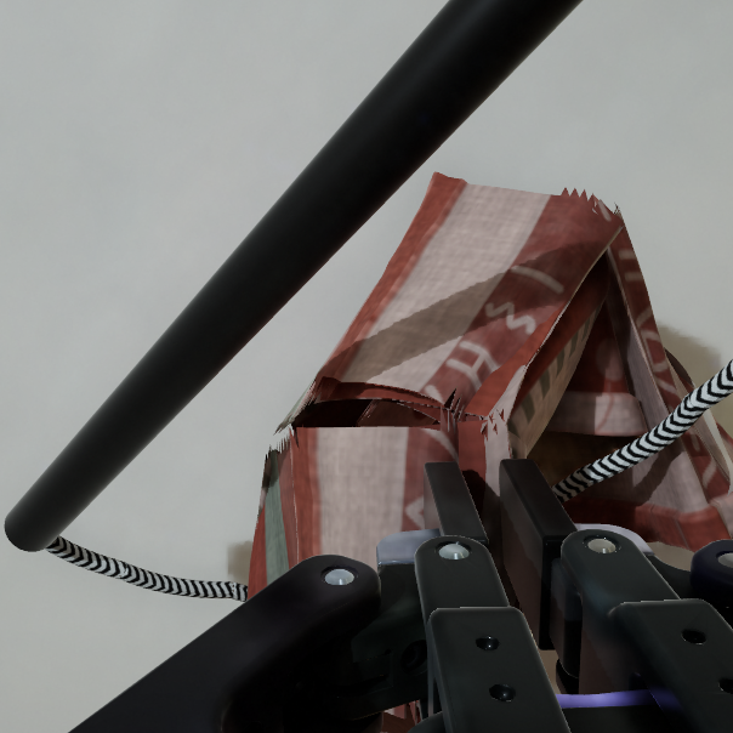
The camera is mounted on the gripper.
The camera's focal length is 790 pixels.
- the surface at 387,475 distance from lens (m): 0.18
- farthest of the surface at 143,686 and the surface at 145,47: surface at 145,47
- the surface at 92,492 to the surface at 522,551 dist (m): 0.11
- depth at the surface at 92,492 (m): 0.20
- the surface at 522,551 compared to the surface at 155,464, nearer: surface at 522,551
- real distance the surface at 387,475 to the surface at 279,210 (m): 0.07
